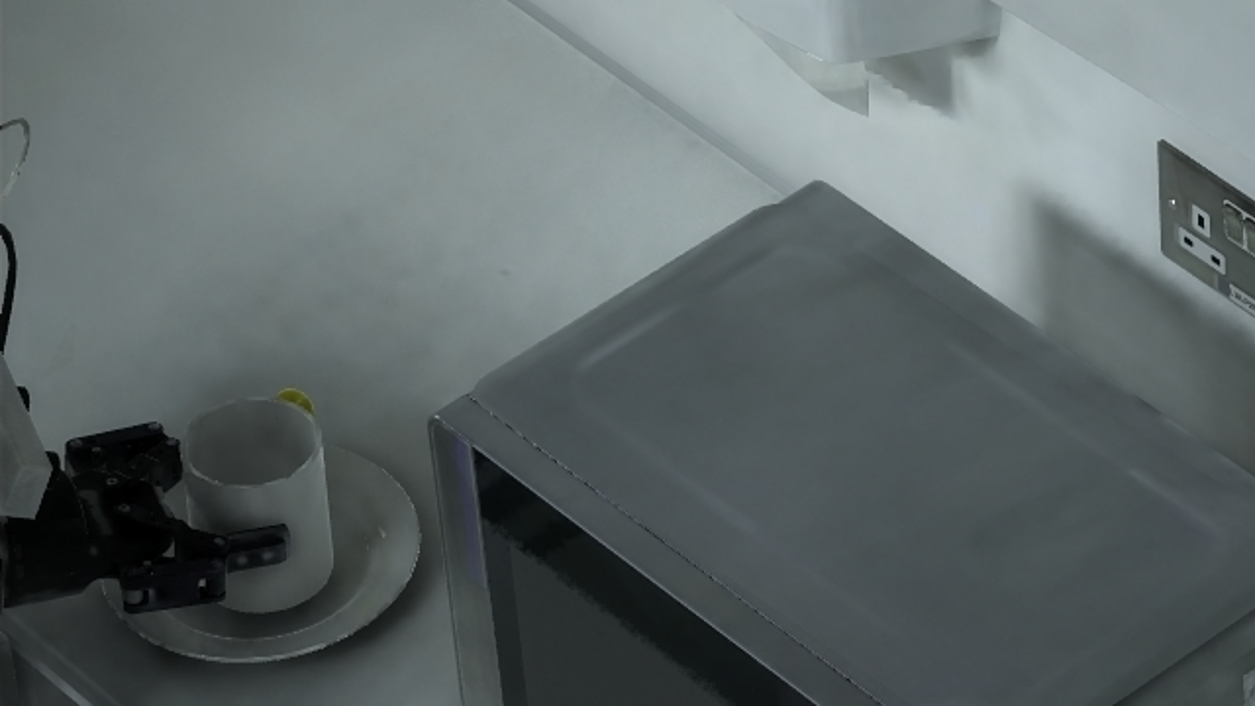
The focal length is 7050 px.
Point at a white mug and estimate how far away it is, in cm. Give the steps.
Location: (220, 455)
Edges: (245, 396), (271, 611)
Apparent size = √((271 - 245)² + (611 - 396)²) = 217 px
True size ≈ 12.6 cm
Depth = focal length · true size / apparent size = 7050 · 12.6 / 217 = 409.4 cm
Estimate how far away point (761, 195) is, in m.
4.392
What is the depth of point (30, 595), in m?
4.024
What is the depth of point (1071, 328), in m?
4.208
